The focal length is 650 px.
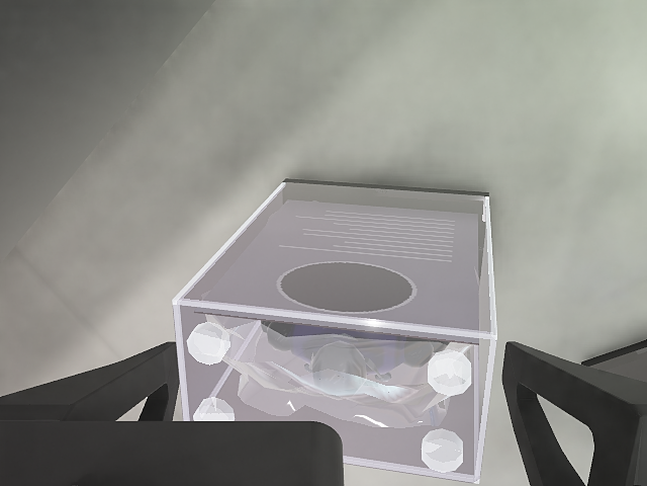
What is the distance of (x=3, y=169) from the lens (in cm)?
18.2

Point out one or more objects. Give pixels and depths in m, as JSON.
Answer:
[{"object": "case", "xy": [380, 271], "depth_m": 0.191}]

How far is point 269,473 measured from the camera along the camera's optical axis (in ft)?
0.355

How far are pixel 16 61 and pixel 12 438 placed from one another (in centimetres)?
7.5

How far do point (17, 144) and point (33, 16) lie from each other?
0.192ft

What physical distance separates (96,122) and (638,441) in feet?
0.598

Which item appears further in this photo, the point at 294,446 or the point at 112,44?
the point at 112,44

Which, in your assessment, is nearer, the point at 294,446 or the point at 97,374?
the point at 294,446

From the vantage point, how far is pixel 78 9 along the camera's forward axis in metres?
0.138

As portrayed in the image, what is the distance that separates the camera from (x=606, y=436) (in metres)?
0.135

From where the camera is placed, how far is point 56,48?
0.475ft

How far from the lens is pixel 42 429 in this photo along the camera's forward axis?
0.389ft

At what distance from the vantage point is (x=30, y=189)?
220 mm

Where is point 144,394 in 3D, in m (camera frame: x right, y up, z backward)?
(-0.046, -0.039, -0.166)

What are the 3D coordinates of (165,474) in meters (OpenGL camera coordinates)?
(-0.027, -0.039, -0.111)

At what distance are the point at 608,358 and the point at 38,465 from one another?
0.761ft

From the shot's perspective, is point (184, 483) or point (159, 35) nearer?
point (184, 483)

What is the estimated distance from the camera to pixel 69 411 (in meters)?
0.123
